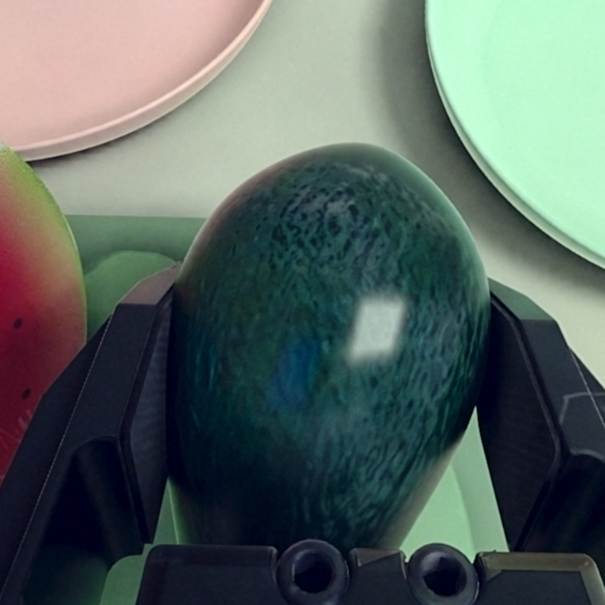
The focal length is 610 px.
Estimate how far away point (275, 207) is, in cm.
9.1
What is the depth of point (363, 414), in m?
0.085
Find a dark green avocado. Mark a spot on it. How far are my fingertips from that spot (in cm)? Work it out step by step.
Where the fingertips would meet: at (325, 291), depth ≈ 12.6 cm
Dark green avocado: at (285, 385), depth ≈ 8.4 cm
Forward = object depth − fingertip depth = 8.4 − 12.6 = -4.2 cm
Right of the fingertips ≈ -0.5 cm
Down from the fingertips ≈ 1.3 cm
Straight-line distance = √(forward² + right² + down²) = √((-4.2)² + (-0.5)² + 1.3²) = 4.4 cm
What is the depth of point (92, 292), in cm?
18.1
